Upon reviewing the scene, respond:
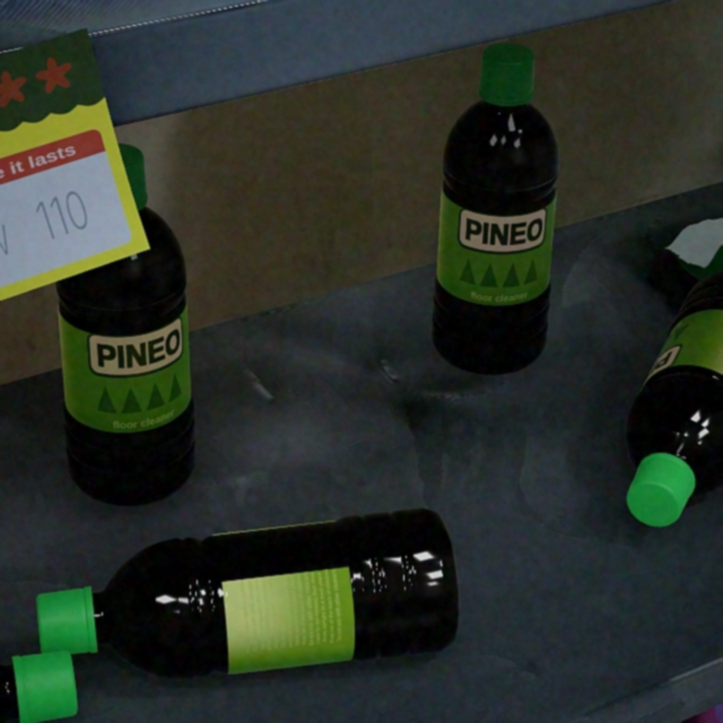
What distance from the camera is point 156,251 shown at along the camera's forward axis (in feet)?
2.973

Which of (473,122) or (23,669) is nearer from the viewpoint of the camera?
(23,669)

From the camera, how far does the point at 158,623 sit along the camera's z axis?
0.830 m

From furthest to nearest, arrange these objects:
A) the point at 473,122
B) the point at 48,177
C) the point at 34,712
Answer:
the point at 473,122 > the point at 34,712 > the point at 48,177

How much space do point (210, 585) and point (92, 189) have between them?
32.4 cm

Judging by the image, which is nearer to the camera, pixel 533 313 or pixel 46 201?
pixel 46 201

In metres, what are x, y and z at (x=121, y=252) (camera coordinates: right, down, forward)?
(-0.072, -0.033, 0.557)

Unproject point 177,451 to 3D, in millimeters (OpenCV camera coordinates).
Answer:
(-96, 47, 967)

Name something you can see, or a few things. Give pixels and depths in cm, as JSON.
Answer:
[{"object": "black bottle", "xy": [184, 599], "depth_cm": 83.1}]

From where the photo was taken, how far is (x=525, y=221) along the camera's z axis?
3.377 ft

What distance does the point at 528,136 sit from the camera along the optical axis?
101.1 cm

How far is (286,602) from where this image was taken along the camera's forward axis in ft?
2.745

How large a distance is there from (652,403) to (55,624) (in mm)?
332

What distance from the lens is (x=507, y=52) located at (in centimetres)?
100.5

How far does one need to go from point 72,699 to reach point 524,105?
41.5 centimetres

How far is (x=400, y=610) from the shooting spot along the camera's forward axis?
844mm

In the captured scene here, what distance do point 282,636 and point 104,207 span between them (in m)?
0.336

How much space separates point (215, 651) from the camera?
0.839 meters
